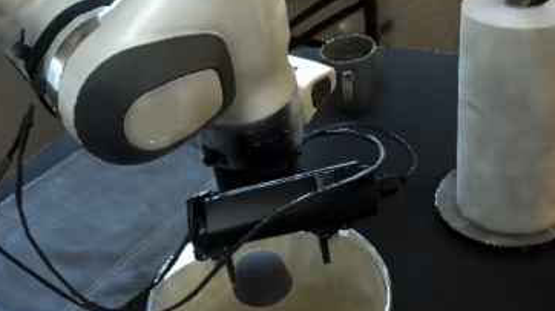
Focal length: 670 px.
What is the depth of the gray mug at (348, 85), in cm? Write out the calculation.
True size ~ 13.2 cm
Edge pixels: (348, 35), (348, 116)
Size in pixels = 116 - 35 = 81 px
Distance from the camera = focal length * true size / size in pixels = 670 * 13.2 / 81 = 109.2 cm
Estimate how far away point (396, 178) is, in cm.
48.4
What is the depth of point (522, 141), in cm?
71.6
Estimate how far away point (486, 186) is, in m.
0.78
